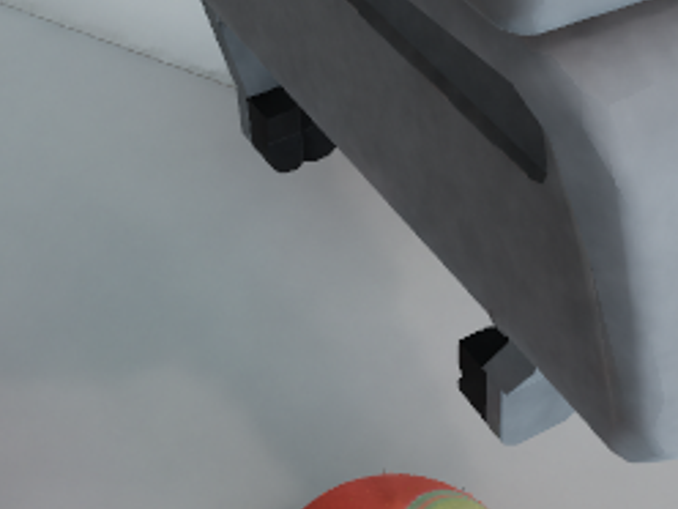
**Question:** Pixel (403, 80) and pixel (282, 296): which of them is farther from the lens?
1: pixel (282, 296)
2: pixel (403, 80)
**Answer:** 1

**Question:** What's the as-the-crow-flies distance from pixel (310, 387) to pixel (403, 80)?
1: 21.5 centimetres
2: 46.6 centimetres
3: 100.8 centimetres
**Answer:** 1

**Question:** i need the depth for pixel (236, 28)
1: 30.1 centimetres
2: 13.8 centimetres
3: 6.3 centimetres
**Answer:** 1

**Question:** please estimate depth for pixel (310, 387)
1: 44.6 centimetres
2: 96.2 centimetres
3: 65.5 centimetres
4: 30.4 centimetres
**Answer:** 1

